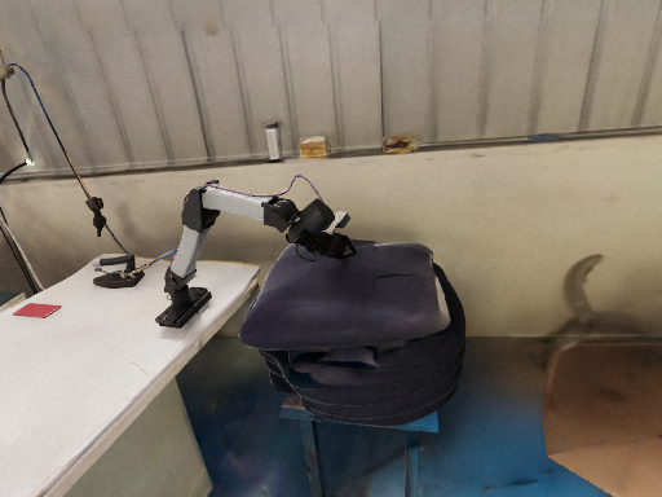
- depth offset pixel (573, 386) relative to the red rectangular block @ (40, 312): 1.5 ft.
- Euclidean the black steam iron @ (131, 275)–pixel (585, 263): 7.0 ft.
- the black steam iron @ (131, 275)-to-small translucent amber block @ (397, 143) depth gap: 1.0 ft.
- farther from viewpoint pixel (445, 483) vs pixel (354, 170): Pixel (354, 170).
- pixel (648, 405) depth from viewpoint: 5.4 ft.
- more remote of pixel (585, 263) and pixel (583, 95): Pixel (585, 263).
- pixel (167, 84) camera range: 5.9 ft.
